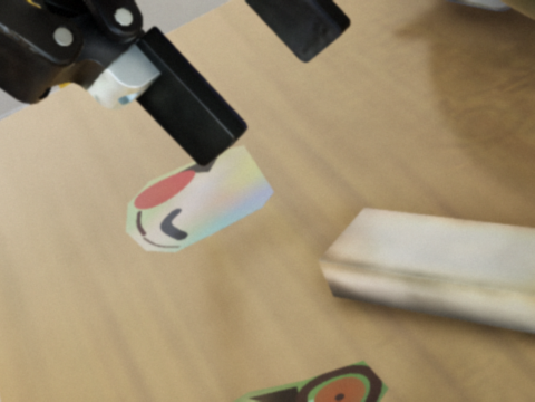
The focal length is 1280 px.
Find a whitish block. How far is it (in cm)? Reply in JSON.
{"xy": [408, 266], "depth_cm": 35.7}
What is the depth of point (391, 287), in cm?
36.2
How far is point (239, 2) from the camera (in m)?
0.60
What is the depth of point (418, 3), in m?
0.53
